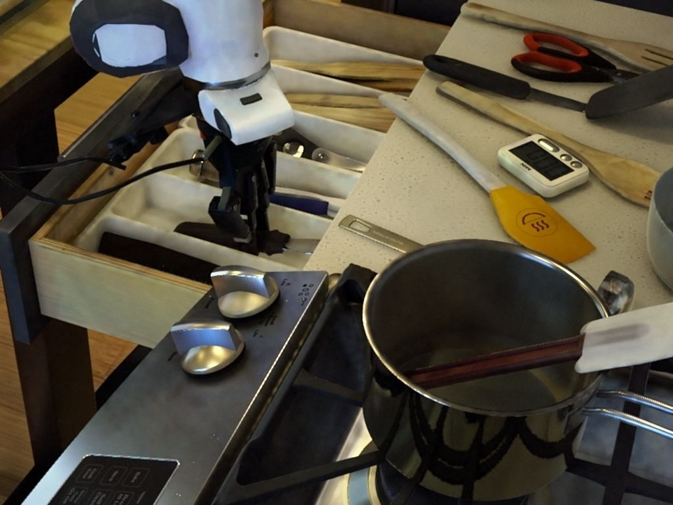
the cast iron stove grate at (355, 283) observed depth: 0.91 m.
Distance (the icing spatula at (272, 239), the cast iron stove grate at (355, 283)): 0.29 m.
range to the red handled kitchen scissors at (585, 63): 1.28 m.
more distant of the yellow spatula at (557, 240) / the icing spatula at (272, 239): The icing spatula.
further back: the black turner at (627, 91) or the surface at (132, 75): The black turner at (627, 91).
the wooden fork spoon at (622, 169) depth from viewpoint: 1.12 m.
